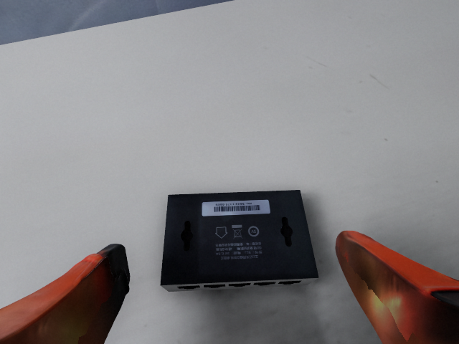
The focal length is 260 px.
The approach-axis offset between the TCP and point (273, 139) is 10.8 cm.
From the fingertips, the distance to point (171, 193) comes to 8.3 cm.
Along the gripper's pointing direction, the black network box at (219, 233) lies ahead of the fingertips by 2.7 cm.
In the gripper's forward direction, the gap from the tips to point (280, 325) measures 0.8 cm.
For alignment with point (273, 139), the direction of travel is right.
The side-to-side move that centers the gripper on the black network box is 0.8 cm to the left.
The left/right displacement of point (280, 325) relative to the tool tip is 2.5 cm to the right.
